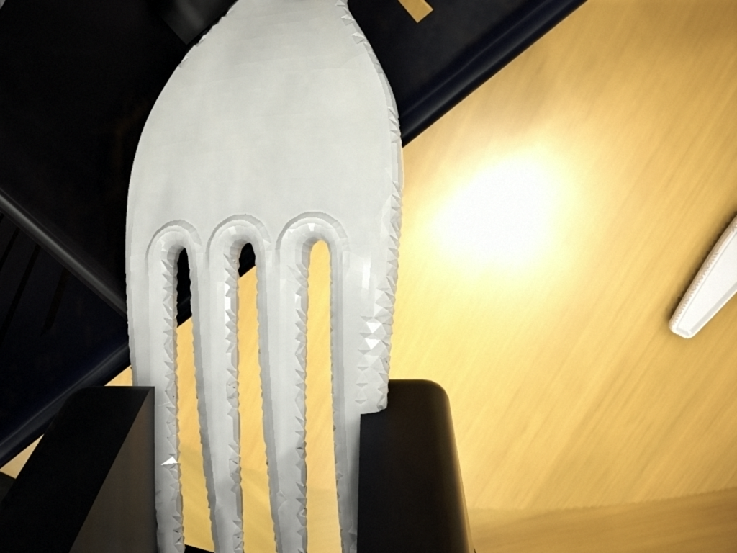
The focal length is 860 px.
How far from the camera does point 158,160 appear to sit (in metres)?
0.072

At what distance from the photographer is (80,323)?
0.275 ft

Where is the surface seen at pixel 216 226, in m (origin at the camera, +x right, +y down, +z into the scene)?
(-0.012, -0.004, 0.068)

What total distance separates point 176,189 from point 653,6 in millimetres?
143

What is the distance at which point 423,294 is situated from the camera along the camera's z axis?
0.206m

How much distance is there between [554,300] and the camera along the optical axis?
212mm

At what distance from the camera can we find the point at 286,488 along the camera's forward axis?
0.066 meters

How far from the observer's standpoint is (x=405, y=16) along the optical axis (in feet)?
0.272

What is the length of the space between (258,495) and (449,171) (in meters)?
0.101

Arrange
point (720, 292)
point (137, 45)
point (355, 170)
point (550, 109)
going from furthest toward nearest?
point (720, 292) > point (550, 109) > point (137, 45) > point (355, 170)

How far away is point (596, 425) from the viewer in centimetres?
23.1

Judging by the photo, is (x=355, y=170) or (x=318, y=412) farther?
(x=318, y=412)

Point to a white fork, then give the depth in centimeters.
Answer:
(270, 100), 6.9 centimeters

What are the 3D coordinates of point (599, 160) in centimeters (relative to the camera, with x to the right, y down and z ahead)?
(5.3, -2.6, 19.6)

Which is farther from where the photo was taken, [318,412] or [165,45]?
[318,412]

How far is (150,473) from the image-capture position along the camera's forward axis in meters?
0.068

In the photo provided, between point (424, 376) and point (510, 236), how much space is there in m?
0.042
